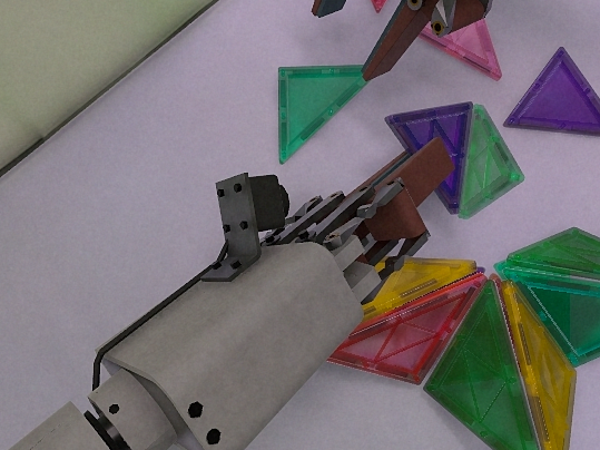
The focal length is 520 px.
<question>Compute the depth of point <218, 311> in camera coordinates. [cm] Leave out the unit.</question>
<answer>18.5</answer>
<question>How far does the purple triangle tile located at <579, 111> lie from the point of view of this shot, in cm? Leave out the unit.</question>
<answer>34.9</answer>
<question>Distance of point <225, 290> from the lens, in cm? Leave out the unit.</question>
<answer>20.5</answer>
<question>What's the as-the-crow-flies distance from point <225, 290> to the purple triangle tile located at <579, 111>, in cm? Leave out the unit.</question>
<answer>27.3</answer>
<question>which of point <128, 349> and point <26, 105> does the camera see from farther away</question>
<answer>point <26, 105></answer>
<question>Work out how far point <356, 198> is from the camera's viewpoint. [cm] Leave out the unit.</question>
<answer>24.7</answer>
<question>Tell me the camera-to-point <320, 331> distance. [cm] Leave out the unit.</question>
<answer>19.5</answer>
